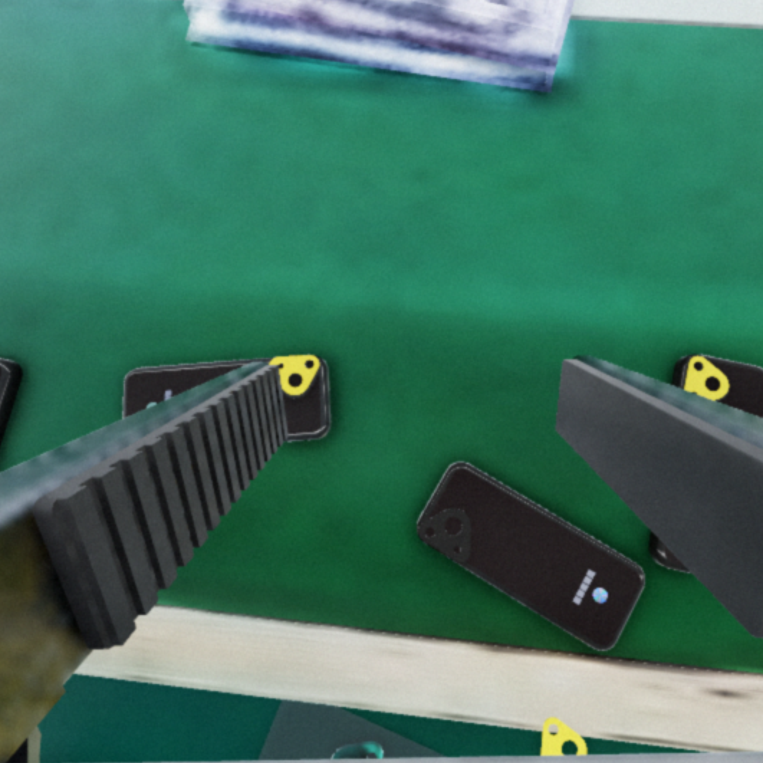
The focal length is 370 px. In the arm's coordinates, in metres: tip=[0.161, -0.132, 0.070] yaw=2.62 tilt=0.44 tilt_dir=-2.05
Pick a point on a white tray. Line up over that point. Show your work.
White tray: at (303, 35)
Where the gripper would land: (421, 413)
Gap right in the picture ≈ -0.066 m
Gap up in the picture ≈ 0.234 m
Picture right, in the arm's axes = (cos(yaw), sin(yaw)) = (cos(2.62), sin(2.62)) = (-0.867, 0.498)
Picture up, in the arm's axes = (-sin(yaw), cos(yaw)) = (-0.498, -0.867)
Move = gap right · picture right + gap up · picture up = -0.066 · (-0.867, 0.498) + 0.234 · (-0.498, -0.867) = (-0.059, -0.236) m
Target = tip + move = (0.161, -0.132) + (-0.059, -0.236) = (0.102, -0.368) m
Length of the move = √((-0.059)² + (-0.236)²) = 0.243 m
Already lined up (within 0.02 m)? 0.243 ≥ 0.02, so no
